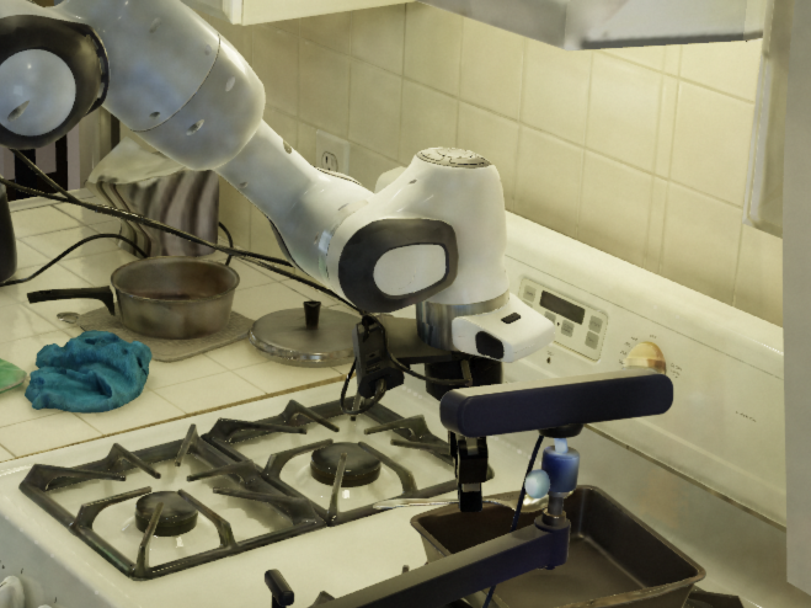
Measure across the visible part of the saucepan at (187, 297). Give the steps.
Physical size ≈ 14.7 cm
Opposite edges: (116, 297), (233, 297)
Size in pixels = 233 − 116 = 117 px
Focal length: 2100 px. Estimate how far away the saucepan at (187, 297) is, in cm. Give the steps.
Depth = focal length × physical size / size in pixels = 2100 × 14.7 / 117 = 263.8 cm
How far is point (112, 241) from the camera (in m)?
2.980
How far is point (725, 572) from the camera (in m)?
2.113
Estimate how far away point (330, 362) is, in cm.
258.2
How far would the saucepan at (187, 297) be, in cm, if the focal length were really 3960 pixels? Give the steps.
Depth = focal length × physical size / size in pixels = 3960 × 14.7 / 117 = 497.5 cm
